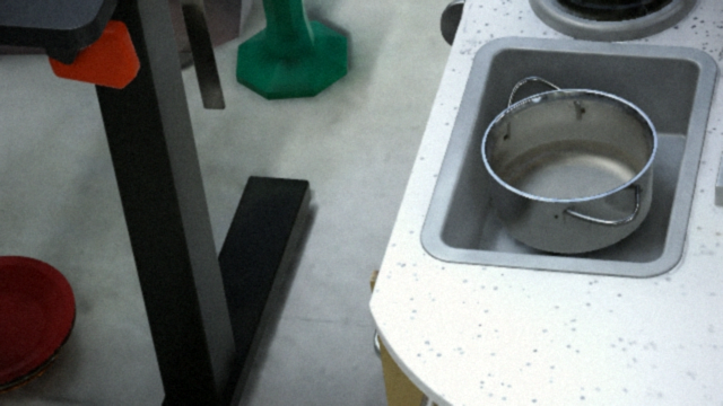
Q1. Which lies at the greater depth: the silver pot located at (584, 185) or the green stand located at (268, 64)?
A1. the green stand

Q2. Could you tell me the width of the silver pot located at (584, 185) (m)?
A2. 0.13 m

